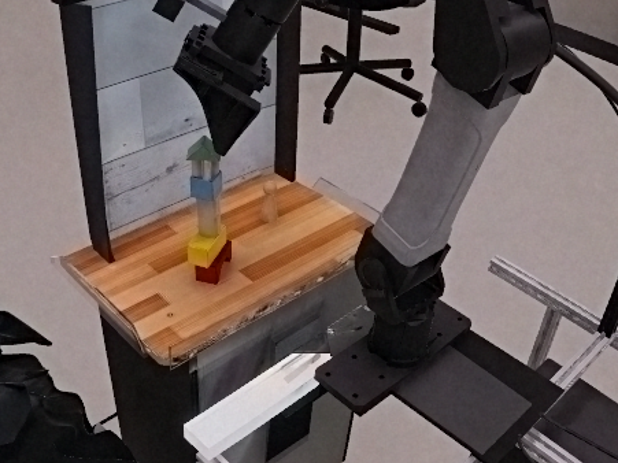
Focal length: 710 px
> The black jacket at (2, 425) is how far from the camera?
653 mm
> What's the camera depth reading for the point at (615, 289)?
806 mm
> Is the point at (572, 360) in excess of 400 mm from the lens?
yes
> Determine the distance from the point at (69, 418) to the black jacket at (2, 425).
76 mm
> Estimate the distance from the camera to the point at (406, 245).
659 mm
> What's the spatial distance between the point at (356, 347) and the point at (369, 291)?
91 mm
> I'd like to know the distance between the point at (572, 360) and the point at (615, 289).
101 mm
